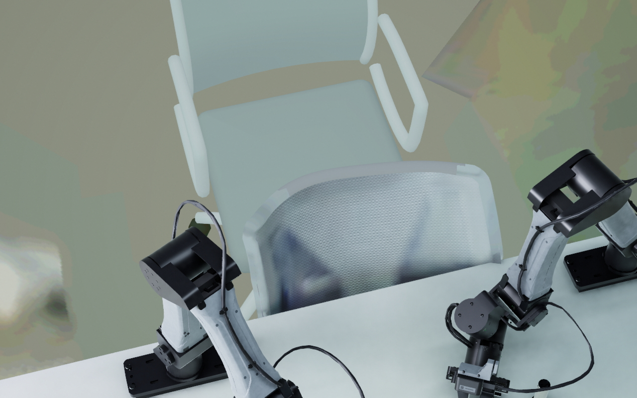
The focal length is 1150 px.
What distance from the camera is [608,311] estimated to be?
6.652ft

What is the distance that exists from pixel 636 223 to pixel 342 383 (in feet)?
1.83

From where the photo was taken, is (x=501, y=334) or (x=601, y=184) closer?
(x=601, y=184)

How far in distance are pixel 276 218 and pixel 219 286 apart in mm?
429

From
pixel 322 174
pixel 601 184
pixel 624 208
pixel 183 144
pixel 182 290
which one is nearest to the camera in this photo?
pixel 182 290

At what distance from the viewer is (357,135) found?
266.2 cm

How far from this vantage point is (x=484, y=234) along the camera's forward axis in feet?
6.79

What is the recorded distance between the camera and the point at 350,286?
84.53 inches

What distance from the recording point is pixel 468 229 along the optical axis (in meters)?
2.07

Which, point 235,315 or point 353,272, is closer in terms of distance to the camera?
point 235,315

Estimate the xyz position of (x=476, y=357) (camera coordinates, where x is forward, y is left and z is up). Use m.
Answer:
(1.868, -0.257, -0.259)

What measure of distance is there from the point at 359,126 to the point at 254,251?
31.25 inches

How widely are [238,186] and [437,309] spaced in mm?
704

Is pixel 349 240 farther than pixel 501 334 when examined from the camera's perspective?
Yes

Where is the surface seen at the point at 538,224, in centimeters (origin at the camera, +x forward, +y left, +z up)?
(174.7, -33.6, -3.8)

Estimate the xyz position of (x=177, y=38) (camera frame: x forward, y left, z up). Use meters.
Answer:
(2.530, 0.311, 0.355)

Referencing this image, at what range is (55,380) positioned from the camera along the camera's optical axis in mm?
1950

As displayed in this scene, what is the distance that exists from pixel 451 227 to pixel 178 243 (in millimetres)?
642

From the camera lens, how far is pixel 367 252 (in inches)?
82.72

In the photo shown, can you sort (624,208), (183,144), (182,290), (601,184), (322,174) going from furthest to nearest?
1. (183,144)
2. (322,174)
3. (624,208)
4. (601,184)
5. (182,290)

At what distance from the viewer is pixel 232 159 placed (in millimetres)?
2619

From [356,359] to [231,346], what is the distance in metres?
0.43

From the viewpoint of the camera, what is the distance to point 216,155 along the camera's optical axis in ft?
8.62
